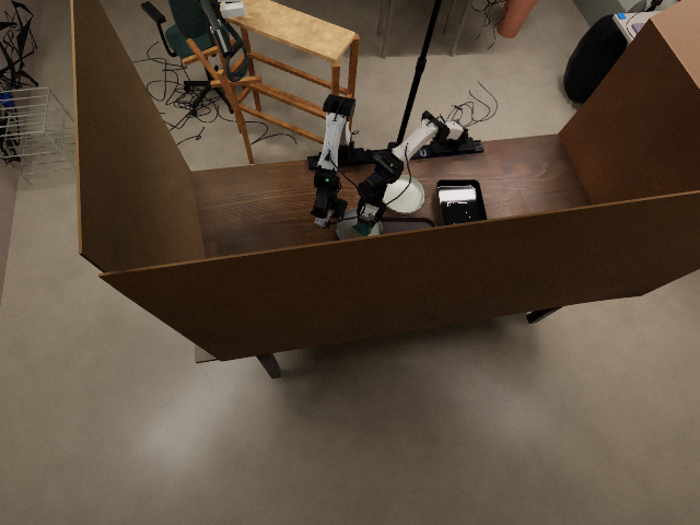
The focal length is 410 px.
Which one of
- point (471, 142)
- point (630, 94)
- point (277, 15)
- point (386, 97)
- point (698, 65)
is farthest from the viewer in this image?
point (386, 97)

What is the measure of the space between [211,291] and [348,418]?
1434mm

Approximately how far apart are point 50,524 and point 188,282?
71.04 inches

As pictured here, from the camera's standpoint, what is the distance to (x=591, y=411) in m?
2.14

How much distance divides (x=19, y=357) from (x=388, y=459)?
6.323 feet

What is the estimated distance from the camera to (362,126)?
2.85 metres

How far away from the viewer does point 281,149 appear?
2.73 meters

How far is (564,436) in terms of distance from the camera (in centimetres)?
207.8

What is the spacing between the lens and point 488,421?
208.6 centimetres

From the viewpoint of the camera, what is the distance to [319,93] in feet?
9.69

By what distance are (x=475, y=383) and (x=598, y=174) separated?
3.823 feet

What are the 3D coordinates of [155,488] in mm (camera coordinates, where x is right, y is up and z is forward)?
(-889, -1034, 1876)

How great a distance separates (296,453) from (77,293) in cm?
146.4

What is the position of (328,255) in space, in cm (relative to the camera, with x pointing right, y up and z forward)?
(-4.1, 1.4, 78.4)

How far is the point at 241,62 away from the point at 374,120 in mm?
958

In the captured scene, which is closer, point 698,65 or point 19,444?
point 698,65

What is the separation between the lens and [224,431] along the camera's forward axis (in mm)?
1992

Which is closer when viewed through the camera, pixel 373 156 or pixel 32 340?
pixel 373 156

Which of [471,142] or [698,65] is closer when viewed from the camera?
[698,65]

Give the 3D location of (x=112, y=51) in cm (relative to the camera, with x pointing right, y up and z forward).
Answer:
(-62.0, 54.9, 106.8)

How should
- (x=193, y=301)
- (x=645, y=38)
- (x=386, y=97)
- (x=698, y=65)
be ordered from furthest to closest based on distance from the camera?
(x=386, y=97) → (x=645, y=38) → (x=698, y=65) → (x=193, y=301)

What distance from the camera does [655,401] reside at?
2.18 metres

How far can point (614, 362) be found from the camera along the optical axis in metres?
2.26
